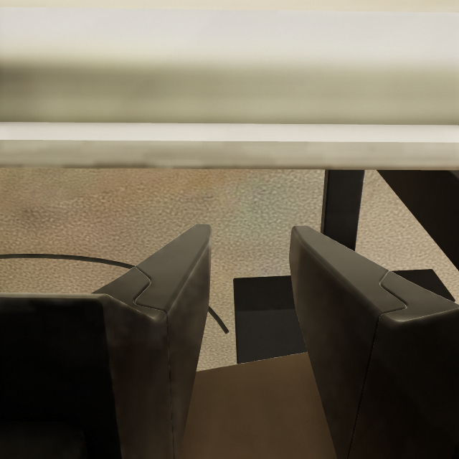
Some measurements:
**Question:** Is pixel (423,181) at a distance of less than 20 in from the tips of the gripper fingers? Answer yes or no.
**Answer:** yes

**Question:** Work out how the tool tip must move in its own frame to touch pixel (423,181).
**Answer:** right by 5.9 in / down by 2.4 in / forward by 8.6 in

